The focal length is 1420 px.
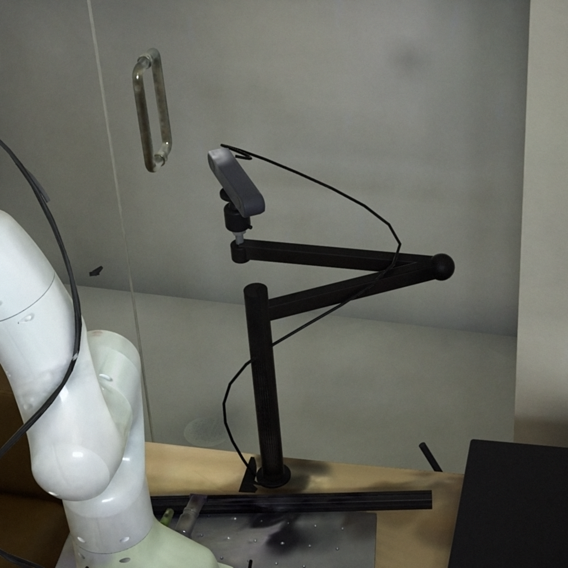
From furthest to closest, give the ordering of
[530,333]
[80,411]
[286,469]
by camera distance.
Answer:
[530,333] → [286,469] → [80,411]

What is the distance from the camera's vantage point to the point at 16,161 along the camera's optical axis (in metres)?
1.604

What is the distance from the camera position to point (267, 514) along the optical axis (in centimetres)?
210.1

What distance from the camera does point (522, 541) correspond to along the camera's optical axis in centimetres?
190.5

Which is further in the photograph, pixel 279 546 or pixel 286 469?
pixel 286 469

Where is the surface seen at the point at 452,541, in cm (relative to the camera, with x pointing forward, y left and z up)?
(191.8, -22.8, -34.7)

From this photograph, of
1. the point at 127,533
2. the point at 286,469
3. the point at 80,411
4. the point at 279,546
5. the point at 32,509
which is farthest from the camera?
the point at 32,509

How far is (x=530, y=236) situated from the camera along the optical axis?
87.59 inches

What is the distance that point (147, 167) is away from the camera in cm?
256.2

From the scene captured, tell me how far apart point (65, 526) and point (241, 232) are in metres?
0.799

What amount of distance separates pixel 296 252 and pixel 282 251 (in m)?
0.021

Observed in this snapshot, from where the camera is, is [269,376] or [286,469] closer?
[269,376]

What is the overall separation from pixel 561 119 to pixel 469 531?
24.48 inches

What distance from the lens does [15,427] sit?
2.515m

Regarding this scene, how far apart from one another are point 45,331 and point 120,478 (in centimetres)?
26.0

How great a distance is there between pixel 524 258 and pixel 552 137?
0.226 metres

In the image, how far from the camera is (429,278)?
6.746 feet

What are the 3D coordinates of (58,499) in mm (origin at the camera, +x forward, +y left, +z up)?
(2601, 413, -395)

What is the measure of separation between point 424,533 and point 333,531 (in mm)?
132

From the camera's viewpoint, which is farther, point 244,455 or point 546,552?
point 244,455

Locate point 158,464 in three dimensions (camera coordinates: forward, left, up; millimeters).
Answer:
(2223, 196, -283)

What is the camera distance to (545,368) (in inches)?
93.31

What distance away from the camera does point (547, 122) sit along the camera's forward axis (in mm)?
2100
